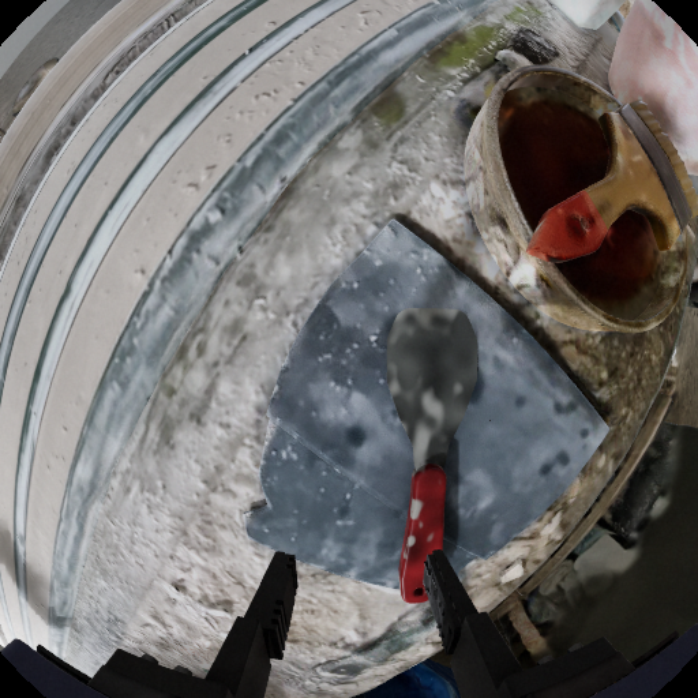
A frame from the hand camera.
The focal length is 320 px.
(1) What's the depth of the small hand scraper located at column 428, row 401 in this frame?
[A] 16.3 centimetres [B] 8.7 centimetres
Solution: [A] 16.3 centimetres
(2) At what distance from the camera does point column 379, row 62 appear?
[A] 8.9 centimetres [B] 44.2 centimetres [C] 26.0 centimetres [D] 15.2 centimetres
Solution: [D] 15.2 centimetres
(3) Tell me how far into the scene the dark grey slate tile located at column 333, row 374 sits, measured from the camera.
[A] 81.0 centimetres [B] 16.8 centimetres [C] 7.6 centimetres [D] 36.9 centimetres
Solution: [B] 16.8 centimetres
